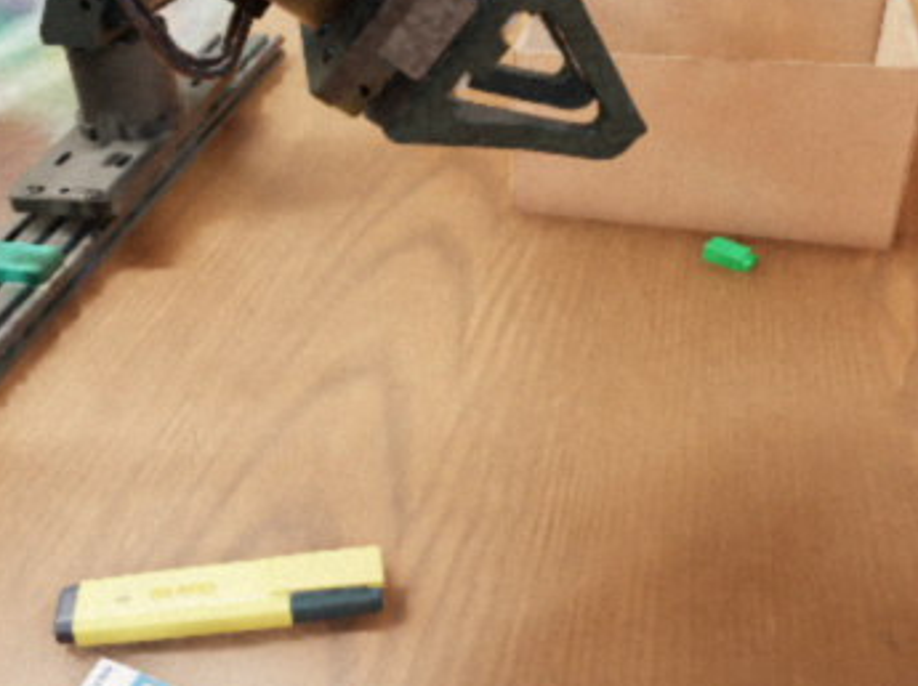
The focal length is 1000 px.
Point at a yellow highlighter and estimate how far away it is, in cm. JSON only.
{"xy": [227, 607], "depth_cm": 34.5}
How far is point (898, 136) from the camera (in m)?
0.478
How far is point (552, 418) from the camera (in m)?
0.427
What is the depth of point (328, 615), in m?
0.346
